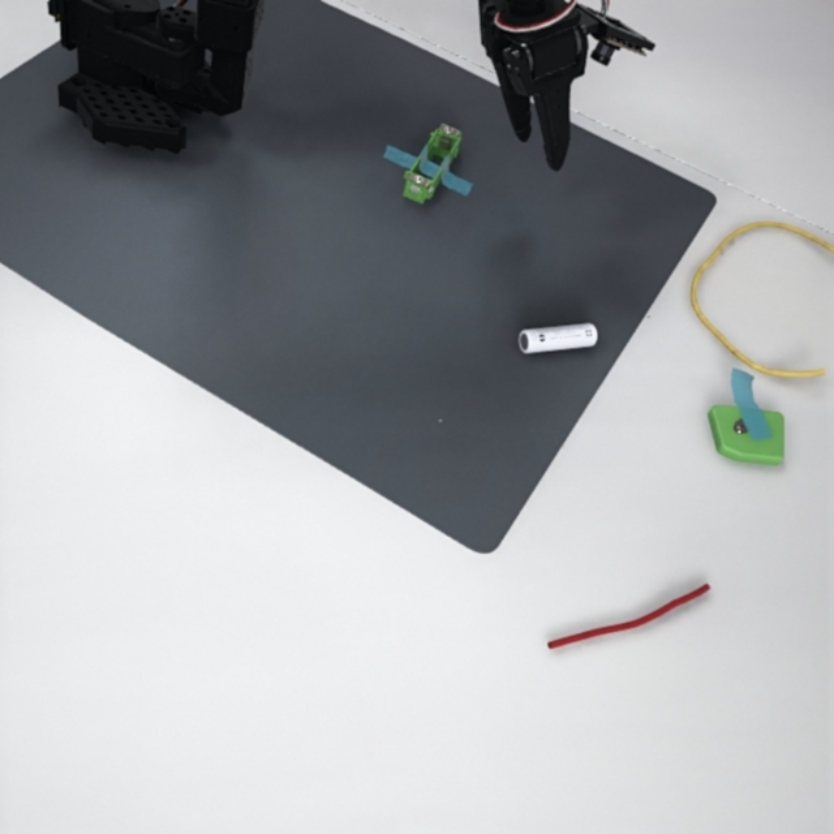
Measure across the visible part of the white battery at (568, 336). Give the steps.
Physical size ≈ 5.1 cm
Edge pixels: (518, 342), (596, 333)
Size in pixels = √((596 - 518)² + (342 - 333)²) = 79 px
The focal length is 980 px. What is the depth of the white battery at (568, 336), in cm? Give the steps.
Distance = focal length · physical size / size in pixels = 980 · 5.1 / 79 = 63.3 cm
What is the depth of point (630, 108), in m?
0.84
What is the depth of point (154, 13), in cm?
62.0
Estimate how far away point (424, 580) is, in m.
0.50
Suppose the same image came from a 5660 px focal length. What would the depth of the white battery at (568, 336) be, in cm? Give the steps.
Distance = focal length · physical size / size in pixels = 5660 · 5.1 / 79 = 365.4 cm
